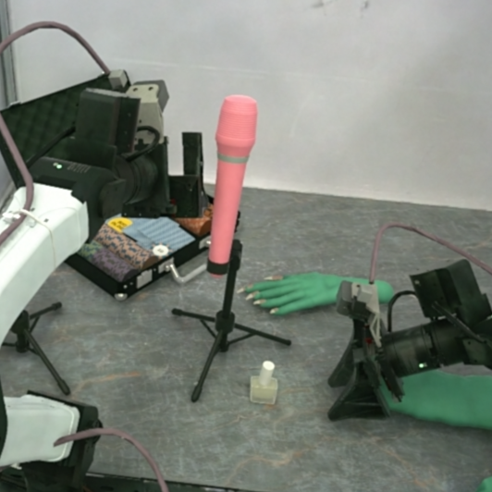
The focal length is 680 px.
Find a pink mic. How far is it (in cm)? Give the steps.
Location: (228, 170)
Edges: (210, 260), (243, 96)
Span in the image = sqrt((243 - 210)^2 + (260 - 96)^2) = 167 px
Physical span ≈ 20.6 cm
Distance from the camera = focal length * physical span / span in the image = 680 * 20.6 / 167 = 83.9 cm
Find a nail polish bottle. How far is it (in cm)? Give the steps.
Location: (263, 395)
Edges: (250, 390), (277, 390)
Span in the image = 277 - 250 = 27 px
Physical span ≈ 3.6 cm
Distance from the camera = focal length * physical span / span in the image = 680 * 3.6 / 27 = 90.7 cm
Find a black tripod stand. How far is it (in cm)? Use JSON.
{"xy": [227, 326], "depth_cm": 96.4}
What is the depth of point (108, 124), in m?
0.66
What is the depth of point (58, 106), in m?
1.23
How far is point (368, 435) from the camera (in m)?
0.90
